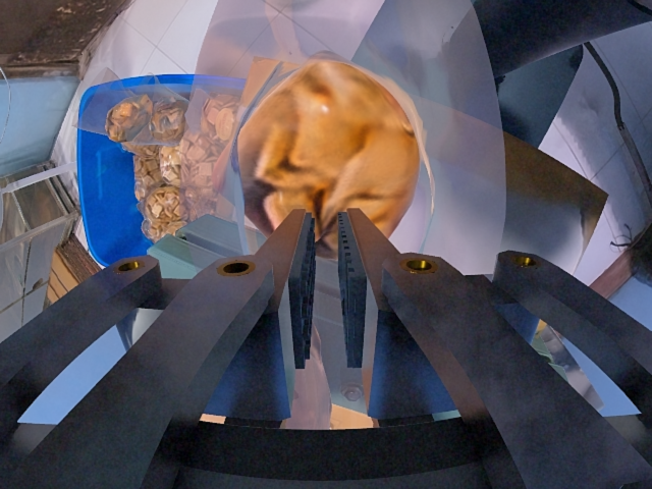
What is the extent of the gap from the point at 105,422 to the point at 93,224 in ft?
3.393

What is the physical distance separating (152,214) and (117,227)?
0.619ft

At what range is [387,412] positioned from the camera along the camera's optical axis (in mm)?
47

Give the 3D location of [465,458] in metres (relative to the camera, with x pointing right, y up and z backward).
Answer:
(0.011, -0.017, -0.018)

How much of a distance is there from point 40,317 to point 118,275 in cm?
1.5

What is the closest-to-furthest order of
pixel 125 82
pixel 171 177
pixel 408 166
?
pixel 408 166 < pixel 125 82 < pixel 171 177

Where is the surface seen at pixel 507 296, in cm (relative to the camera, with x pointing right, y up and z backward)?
(2.9, -0.8, -4.2)

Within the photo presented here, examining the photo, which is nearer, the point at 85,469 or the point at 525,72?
the point at 85,469

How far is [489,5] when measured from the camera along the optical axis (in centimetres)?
28.8

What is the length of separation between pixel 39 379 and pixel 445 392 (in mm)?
60

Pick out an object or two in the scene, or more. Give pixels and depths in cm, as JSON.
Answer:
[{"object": "clear snack bag", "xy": [159, 114], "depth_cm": 53.6}]

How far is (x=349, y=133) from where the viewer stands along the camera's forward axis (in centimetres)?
13.4

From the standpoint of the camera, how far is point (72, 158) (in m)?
1.231

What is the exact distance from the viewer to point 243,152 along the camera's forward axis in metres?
0.135

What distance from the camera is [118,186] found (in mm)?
816

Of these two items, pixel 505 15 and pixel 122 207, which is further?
pixel 122 207

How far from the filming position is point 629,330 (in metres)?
0.022

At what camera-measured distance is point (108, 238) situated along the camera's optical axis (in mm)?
822
